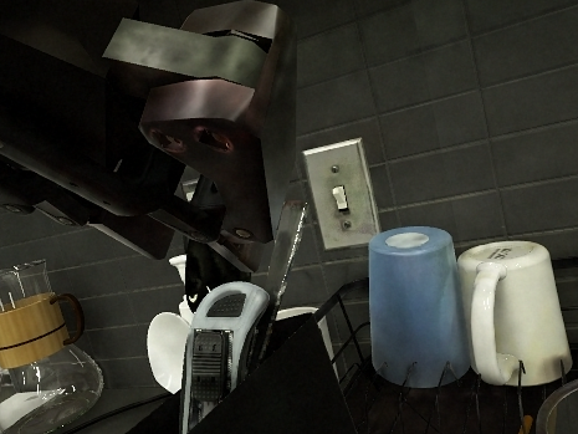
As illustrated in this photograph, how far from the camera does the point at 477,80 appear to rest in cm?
40.2

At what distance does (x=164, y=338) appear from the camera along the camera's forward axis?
0.268 metres

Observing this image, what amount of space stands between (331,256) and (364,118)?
155 millimetres

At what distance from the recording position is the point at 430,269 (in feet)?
1.150

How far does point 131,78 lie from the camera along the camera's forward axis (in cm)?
8.2

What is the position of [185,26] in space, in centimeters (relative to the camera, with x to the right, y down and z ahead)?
(-2.0, -3.6, 8.6)

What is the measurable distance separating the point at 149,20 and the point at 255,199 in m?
0.509

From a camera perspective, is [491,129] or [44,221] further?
[44,221]

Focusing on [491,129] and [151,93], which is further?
[491,129]

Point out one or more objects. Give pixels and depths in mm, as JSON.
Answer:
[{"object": "blue cup", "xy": [430, 290], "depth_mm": 353}, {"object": "white cup", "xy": [500, 304], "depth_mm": 335}, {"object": "glass coffee maker", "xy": [68, 377], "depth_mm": 600}]

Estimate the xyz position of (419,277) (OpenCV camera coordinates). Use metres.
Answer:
(0.105, 0.049, 0.351)

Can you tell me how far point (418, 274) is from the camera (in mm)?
351

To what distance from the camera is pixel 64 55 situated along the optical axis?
0.244 feet

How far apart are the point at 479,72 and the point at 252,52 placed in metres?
0.385

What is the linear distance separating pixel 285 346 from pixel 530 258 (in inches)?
7.97

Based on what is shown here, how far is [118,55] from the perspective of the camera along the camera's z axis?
7.8cm

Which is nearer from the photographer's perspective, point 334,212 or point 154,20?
point 334,212

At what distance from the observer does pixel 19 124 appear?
0.090 meters
